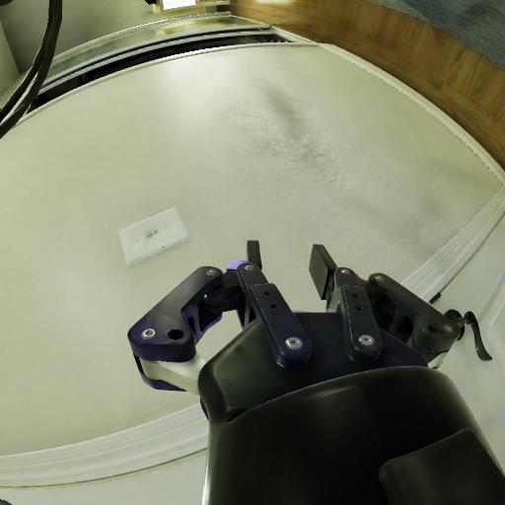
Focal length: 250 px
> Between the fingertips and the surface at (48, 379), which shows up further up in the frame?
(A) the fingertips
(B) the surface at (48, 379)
(A)
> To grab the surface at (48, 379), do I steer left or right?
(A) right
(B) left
(B)
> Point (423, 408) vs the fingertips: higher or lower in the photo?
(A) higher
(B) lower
(B)
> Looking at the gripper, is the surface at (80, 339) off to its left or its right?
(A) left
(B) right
(A)
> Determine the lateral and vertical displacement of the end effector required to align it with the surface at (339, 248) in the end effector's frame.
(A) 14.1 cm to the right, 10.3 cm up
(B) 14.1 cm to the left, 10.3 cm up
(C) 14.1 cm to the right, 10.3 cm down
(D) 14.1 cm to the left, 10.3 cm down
(C)
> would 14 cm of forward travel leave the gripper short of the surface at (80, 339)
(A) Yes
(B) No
(B)
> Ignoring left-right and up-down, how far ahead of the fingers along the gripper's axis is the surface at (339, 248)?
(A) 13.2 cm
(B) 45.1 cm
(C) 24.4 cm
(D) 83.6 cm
(C)
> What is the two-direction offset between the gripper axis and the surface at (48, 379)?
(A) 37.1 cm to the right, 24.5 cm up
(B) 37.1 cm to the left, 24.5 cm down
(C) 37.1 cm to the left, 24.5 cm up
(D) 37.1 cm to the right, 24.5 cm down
(B)
